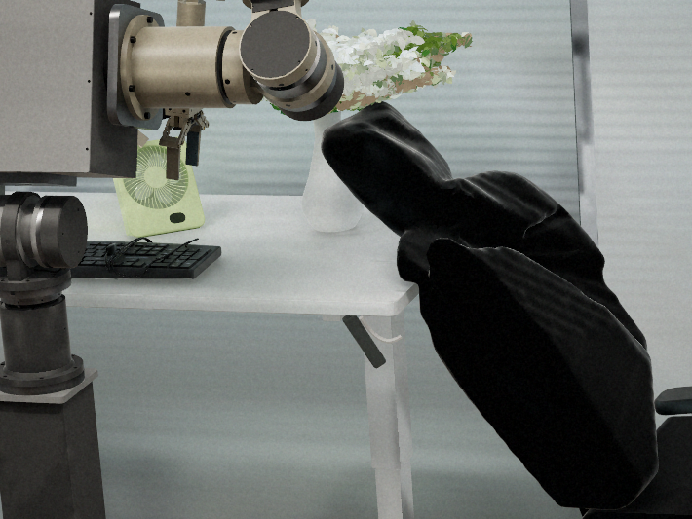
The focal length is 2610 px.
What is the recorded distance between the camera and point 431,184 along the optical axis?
4.062 metres

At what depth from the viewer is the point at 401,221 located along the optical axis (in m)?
4.072

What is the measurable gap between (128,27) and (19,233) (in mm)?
346

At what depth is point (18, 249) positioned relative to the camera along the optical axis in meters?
3.851

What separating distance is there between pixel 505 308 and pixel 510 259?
96 mm

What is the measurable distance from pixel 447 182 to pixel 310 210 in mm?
321

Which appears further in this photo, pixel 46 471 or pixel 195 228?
pixel 195 228

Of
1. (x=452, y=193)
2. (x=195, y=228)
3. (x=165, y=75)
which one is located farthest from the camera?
(x=195, y=228)

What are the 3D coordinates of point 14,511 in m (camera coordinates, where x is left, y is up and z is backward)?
(0.504, -0.384, -3.971)

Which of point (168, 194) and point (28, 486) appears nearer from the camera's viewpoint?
point (28, 486)

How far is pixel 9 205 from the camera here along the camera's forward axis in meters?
3.855

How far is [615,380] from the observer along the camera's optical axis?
4012mm

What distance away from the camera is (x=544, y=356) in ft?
12.871

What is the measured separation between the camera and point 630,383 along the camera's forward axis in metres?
4.040

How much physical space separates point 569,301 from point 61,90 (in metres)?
0.853

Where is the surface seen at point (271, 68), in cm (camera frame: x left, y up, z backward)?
(10.5, 26.9, -368.1)

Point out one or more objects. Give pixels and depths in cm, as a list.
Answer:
- white flower bouquet (396, 72): 417.1 cm

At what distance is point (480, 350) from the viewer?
12.968ft
